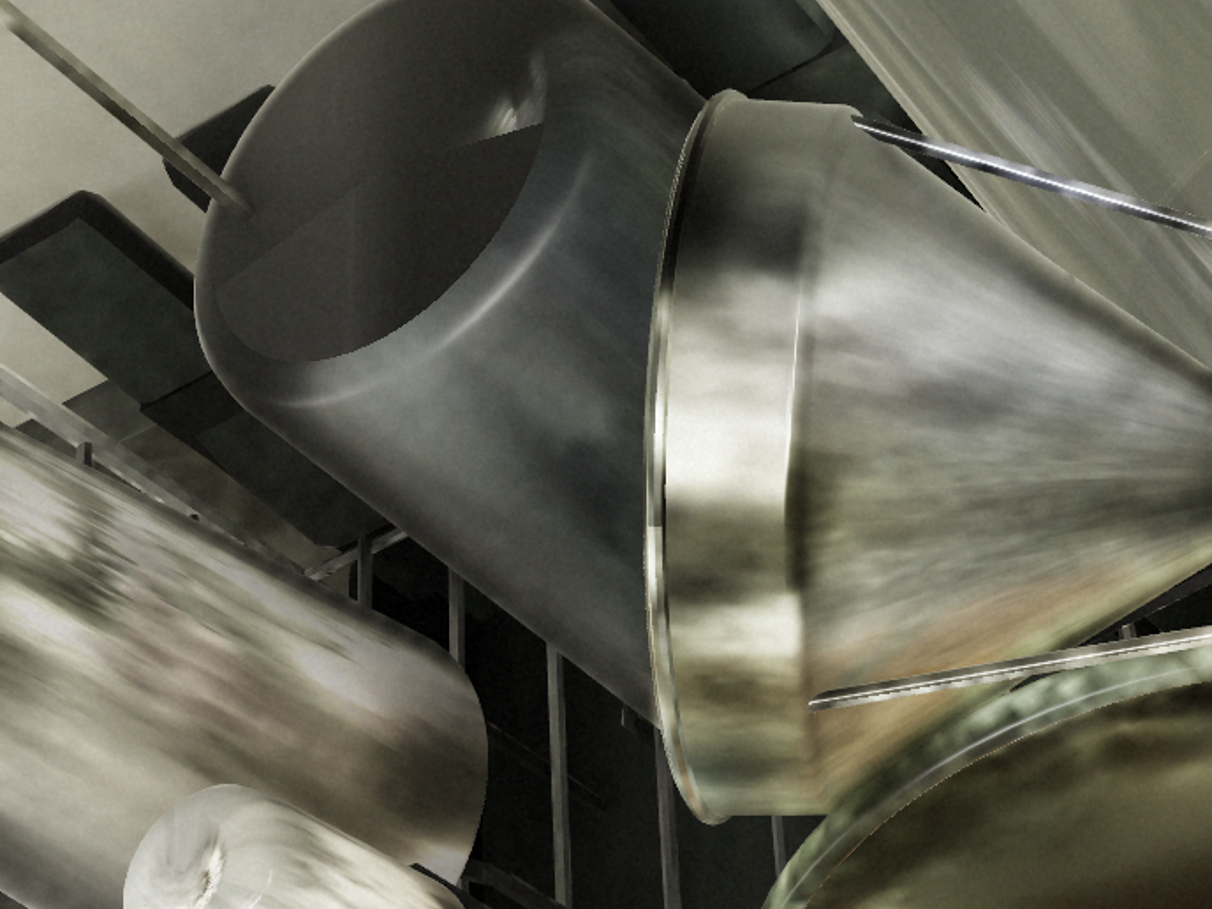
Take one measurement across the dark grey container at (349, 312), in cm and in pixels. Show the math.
Real span ≈ 8.2 cm
Edge pixels: (275, 433), (601, 10)
Span in the image = √((601 − 275)² + (433 − 10)²) = 534 px
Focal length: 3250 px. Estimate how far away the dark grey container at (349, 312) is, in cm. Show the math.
Distance from the camera = focal length × real span ÷ span in the image = 3250 × 8.2 ÷ 534 = 49.9 cm
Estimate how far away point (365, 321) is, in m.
0.493
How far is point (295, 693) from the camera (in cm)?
50.8
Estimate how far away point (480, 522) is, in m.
0.514
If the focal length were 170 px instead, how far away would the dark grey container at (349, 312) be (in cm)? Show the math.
Distance from the camera = focal length × real span ÷ span in the image = 170 × 8.2 ÷ 534 = 2.6 cm
